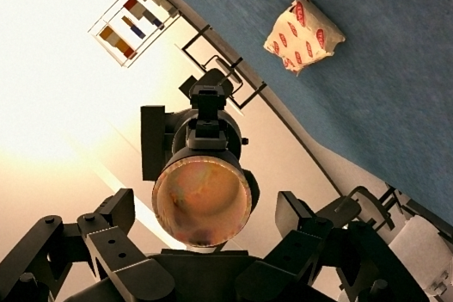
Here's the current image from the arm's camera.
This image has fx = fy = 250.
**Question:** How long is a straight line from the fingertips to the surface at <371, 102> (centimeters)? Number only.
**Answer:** 27.2

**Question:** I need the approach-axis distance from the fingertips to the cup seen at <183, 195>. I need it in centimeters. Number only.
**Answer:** 2.6

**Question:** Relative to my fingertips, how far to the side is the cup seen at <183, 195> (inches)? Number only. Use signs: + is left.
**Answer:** 0.6

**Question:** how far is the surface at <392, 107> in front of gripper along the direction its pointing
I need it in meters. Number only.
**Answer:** 0.107

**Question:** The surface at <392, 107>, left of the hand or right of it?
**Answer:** right

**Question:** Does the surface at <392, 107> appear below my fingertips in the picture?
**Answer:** no

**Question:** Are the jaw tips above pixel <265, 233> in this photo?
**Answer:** yes

